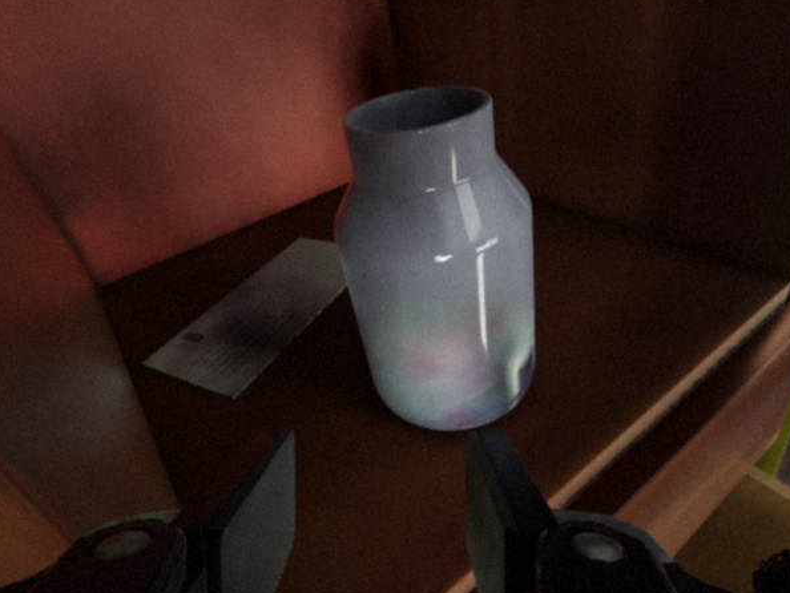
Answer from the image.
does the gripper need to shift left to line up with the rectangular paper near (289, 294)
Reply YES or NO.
YES
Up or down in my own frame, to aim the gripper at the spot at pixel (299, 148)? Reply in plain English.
In the gripper frame, the vertical direction toward the spot at pixel (299, 148) is up.
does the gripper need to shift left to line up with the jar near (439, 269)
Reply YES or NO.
NO
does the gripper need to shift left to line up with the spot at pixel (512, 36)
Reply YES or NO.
NO
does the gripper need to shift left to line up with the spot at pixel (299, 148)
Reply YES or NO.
YES
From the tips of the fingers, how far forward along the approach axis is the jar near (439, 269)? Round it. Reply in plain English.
Only counting the approach direction, the jar near (439, 269) is forward of the fingertip plane by 10 cm.
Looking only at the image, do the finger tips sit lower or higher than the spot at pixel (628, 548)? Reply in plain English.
The finger tips are higher in the image.
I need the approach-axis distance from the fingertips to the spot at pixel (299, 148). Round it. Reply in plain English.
In the pointing direction, the distance still to close between the jaws and the spot at pixel (299, 148) is 40 cm.
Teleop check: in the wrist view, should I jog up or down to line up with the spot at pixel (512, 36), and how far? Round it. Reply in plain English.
To line the gripper up with the spot at pixel (512, 36) in its own frame, it must move 21 cm up.
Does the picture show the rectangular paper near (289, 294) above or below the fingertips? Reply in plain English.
In the picture, the rectangular paper near (289, 294) is above the fingertips.
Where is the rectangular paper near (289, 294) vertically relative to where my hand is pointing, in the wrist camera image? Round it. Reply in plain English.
The vertical component of the rectangular paper near (289, 294)'s offset from the gripper axis, in the wrist image, is 2 cm up.
